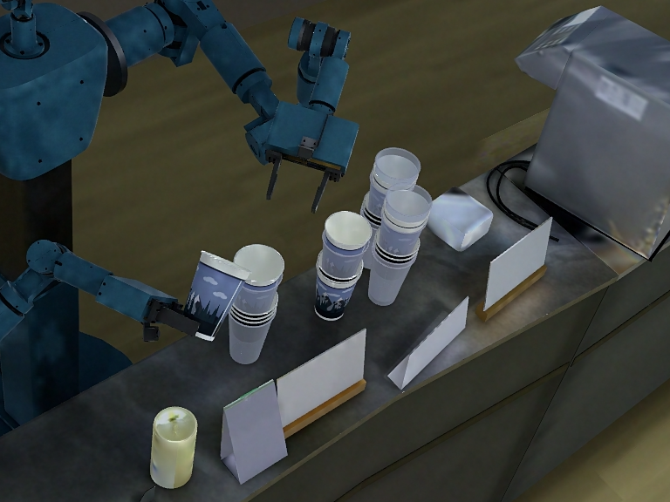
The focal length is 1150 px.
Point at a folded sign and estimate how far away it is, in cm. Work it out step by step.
Pixel: (249, 443)
Endpoints: (220, 453), (280, 415)
Span in pixels = √((280 − 220)² + (453 − 415)²) = 71 px
True span ≈ 12.5 cm
Distance = focal length × true span / span in pixels = 1150 × 12.5 / 71 = 202.5 cm
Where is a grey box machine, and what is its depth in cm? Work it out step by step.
Pixel: (643, 103)
Endpoints: (560, 209), (653, 33)
Span in pixels = √((653 − 560)² + (209 − 33)²) = 199 px
True span ≈ 44.4 cm
Distance = focal length × true span / span in pixels = 1150 × 44.4 / 199 = 256.6 cm
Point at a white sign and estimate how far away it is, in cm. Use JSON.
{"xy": [317, 385], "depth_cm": 211.0}
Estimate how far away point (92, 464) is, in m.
2.01
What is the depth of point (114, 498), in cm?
197.4
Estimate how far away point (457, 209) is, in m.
2.51
